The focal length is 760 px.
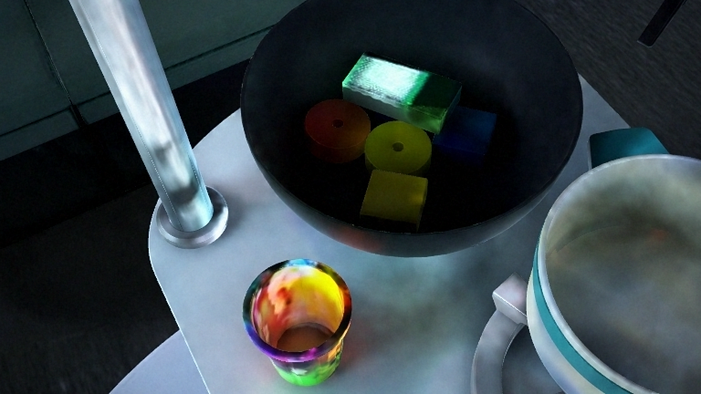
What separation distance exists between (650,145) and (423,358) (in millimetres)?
157

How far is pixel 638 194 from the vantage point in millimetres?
388

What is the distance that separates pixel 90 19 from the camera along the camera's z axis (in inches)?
11.81

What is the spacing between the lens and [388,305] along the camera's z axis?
1.380 ft

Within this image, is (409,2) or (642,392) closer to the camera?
(642,392)

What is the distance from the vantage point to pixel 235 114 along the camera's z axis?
49.8 centimetres

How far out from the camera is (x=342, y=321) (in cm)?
35.4

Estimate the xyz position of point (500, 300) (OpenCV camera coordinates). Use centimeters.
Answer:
(7.7, 5.3, 39.4)

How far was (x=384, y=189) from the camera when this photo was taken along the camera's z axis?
401mm

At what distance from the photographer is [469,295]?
1.385 ft

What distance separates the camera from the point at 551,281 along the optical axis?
39.3 cm

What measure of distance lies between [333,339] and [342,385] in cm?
5.8

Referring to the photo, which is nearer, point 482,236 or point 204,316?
point 482,236

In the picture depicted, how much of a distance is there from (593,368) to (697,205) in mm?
121

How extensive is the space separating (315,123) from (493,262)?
127mm

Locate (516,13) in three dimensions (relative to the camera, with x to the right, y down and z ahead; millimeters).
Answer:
(91, -101, 418)
